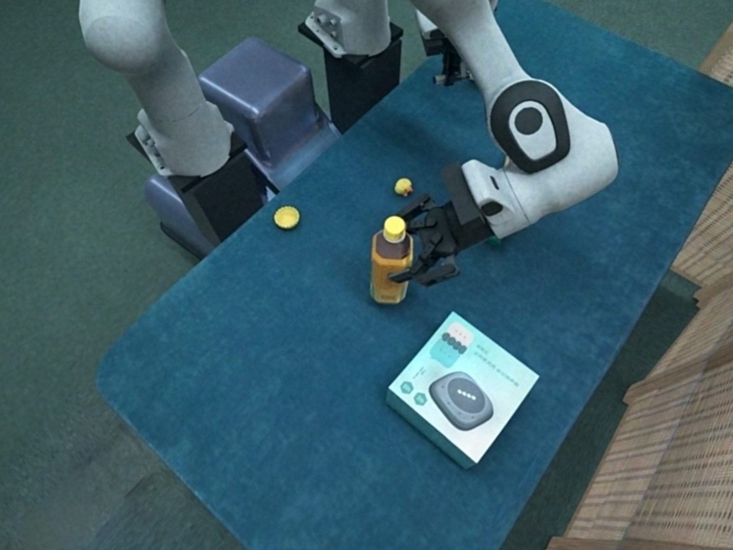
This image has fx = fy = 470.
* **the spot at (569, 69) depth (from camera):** 1.107 m
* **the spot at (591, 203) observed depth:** 0.937 m
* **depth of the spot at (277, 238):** 0.912 m
